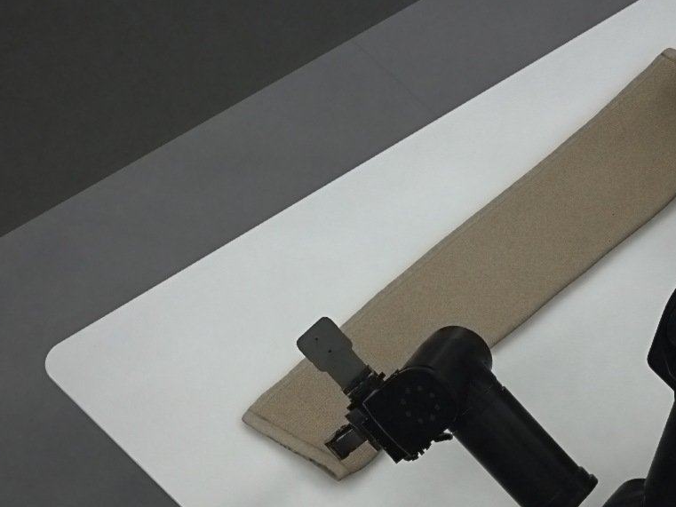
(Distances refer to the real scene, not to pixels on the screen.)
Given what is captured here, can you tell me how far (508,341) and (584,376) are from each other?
106 mm

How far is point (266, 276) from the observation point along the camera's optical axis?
14.546ft

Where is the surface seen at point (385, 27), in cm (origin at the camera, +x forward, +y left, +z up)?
(590.3, -7.6, 36.5)

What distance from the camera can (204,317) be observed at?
172.86 inches

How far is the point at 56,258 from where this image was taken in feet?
18.284

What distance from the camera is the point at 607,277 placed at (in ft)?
14.487

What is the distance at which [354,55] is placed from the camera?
19.223 feet

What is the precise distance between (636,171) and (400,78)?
1.338 metres

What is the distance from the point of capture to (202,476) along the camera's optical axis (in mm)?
4221

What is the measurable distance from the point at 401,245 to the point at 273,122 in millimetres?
1324

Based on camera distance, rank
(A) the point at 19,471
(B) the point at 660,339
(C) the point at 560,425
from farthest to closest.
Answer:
(A) the point at 19,471 → (C) the point at 560,425 → (B) the point at 660,339

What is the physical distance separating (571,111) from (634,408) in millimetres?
499

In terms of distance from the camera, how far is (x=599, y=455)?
13.861 feet

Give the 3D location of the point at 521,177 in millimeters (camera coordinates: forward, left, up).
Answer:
(4524, -227, 94)

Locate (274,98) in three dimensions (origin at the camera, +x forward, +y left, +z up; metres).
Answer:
(5.798, 0.101, 0.246)

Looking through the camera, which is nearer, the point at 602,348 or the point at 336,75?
the point at 602,348

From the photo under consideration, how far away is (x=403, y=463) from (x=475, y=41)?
1.751 m

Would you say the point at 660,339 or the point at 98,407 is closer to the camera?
the point at 660,339

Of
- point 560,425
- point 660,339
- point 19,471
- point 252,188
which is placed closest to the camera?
point 660,339

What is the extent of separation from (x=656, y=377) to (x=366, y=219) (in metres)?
0.432

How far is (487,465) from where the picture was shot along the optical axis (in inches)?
151.99

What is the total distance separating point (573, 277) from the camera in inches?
173.30

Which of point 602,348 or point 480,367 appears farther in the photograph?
point 602,348
